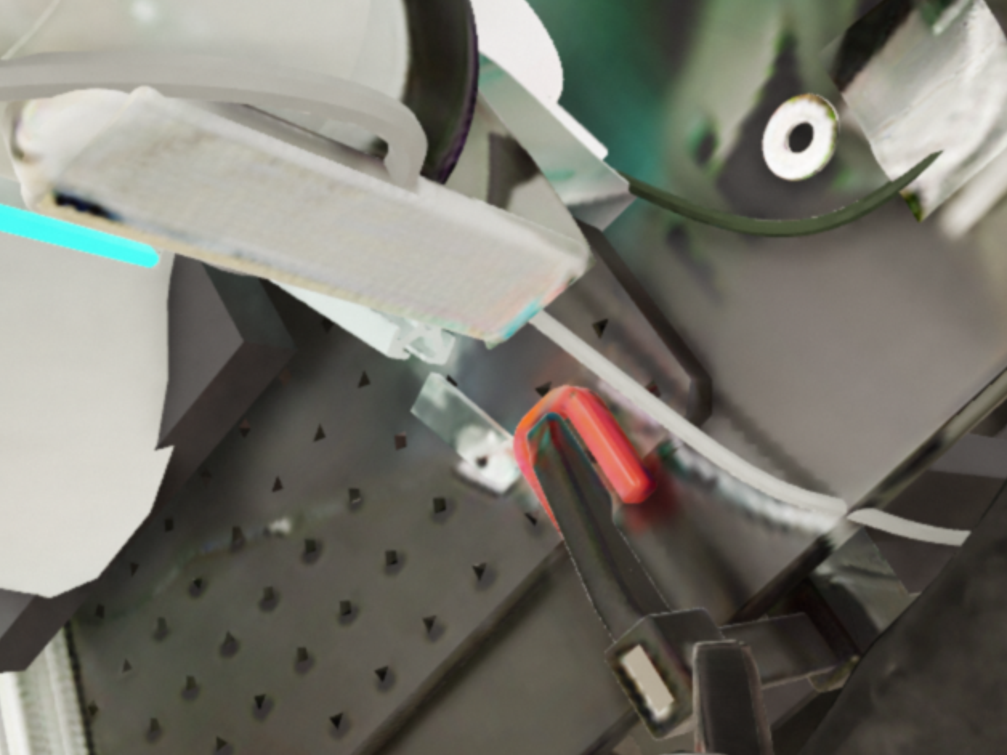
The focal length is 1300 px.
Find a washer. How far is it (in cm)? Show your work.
Position in the image: (796, 164)
Opposite edges: (781, 177), (821, 97)
Span in pixels = √((821 − 781)² + (177 − 97)²) = 89 px
Actual span ≈ 2.2 cm
Distance from the camera = focal length × actual span ÷ span in pixels = 1300 × 2.2 ÷ 89 = 32.1 cm
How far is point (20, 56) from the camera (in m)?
0.19
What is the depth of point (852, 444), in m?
0.33
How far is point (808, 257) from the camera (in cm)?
34.0
